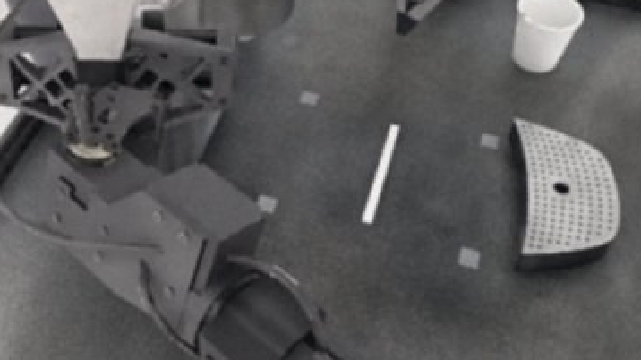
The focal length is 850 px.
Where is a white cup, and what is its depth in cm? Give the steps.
Location: (536, 45)
Edges: (516, 28), (572, 34)
Size in pixels = sqrt((572 - 516)^2 + (34 - 28)^2) = 56 px
Physical size: about 6.5 cm
Depth = focal length * physical size / size in pixels = 850 * 6.5 / 56 = 98.7 cm
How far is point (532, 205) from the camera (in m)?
0.883
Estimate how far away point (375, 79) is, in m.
1.064
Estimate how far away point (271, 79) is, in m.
1.066
